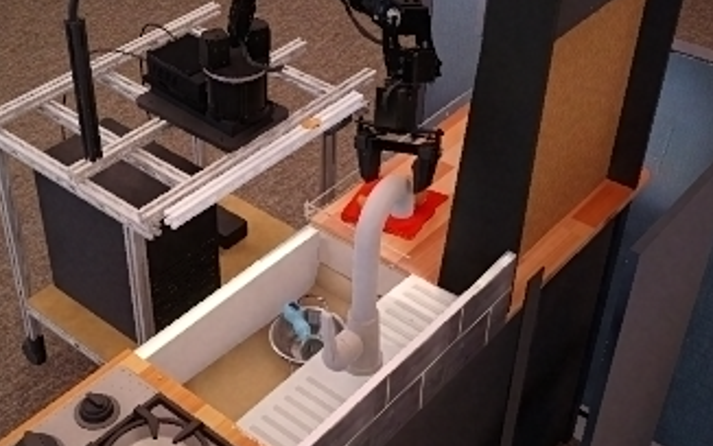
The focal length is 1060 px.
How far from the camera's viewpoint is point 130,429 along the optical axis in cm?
107.6

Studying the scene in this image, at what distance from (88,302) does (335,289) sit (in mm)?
520

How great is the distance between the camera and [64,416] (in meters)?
1.101

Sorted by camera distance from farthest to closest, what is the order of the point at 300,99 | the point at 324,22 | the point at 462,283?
the point at 324,22 → the point at 300,99 → the point at 462,283

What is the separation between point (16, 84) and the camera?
8.606ft

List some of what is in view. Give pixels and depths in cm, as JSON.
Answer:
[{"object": "tap spout", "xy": [366, 243], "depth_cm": 107.5}, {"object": "tap lever", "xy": [337, 348], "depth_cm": 113.0}, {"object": "scoop", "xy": [302, 331], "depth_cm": 132.7}]

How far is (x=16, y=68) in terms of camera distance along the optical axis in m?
2.681

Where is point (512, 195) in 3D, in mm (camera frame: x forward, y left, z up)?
(1158, -168, 30)

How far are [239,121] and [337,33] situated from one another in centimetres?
142.1

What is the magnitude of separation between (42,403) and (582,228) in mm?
983

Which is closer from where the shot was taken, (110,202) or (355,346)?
(355,346)

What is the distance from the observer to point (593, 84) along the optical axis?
50.96 inches

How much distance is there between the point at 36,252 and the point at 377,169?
1.209 meters

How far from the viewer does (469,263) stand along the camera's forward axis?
1248mm

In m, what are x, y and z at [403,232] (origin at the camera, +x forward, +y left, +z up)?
(1.367, -0.060, -0.012)

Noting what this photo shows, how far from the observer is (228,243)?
1877 mm

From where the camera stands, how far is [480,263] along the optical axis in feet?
4.065

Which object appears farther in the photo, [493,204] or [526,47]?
[493,204]
